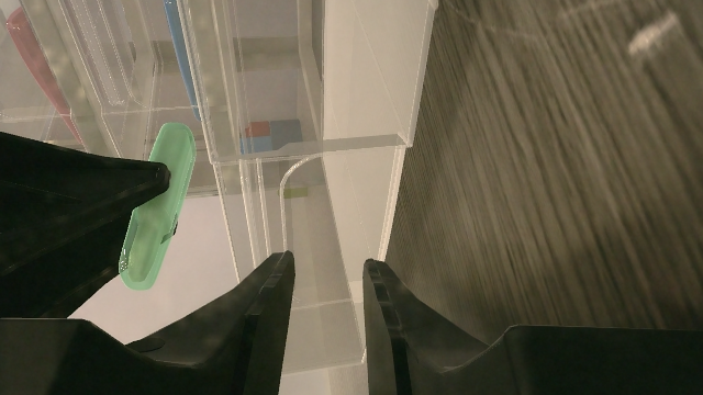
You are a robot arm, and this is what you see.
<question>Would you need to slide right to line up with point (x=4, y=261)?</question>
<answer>No.</answer>
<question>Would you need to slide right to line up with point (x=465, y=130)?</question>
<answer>Yes.</answer>
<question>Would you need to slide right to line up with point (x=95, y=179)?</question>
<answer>No.</answer>
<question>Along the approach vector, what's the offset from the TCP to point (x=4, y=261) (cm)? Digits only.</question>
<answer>1.5</answer>
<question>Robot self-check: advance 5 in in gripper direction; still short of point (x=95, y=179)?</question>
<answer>No.</answer>
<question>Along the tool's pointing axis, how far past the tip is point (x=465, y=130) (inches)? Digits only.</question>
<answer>0.4</answer>
